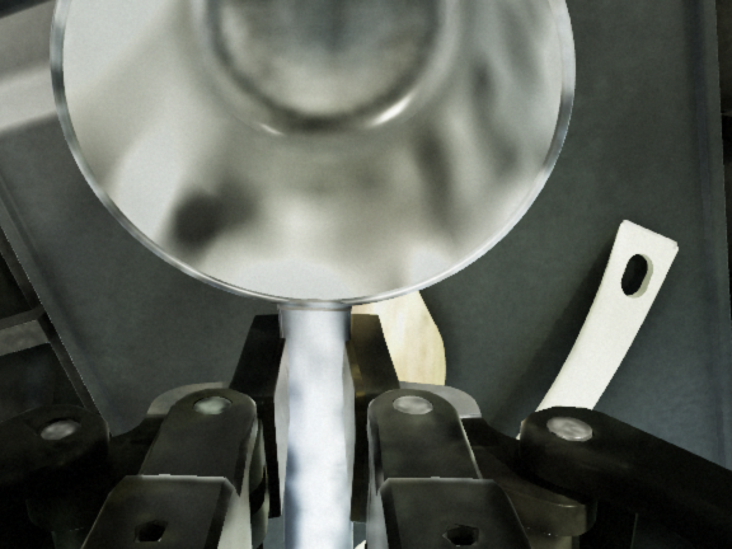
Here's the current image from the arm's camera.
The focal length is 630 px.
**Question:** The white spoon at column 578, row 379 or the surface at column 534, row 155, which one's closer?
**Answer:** surface at column 534, row 155

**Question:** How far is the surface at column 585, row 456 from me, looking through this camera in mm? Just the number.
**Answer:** 73

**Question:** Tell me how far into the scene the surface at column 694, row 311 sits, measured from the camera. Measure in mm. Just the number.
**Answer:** 232

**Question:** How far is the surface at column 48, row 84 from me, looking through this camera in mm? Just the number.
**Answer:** 191

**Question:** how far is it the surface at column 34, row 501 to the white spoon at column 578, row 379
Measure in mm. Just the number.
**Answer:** 185

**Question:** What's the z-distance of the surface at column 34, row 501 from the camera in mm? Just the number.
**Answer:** 71

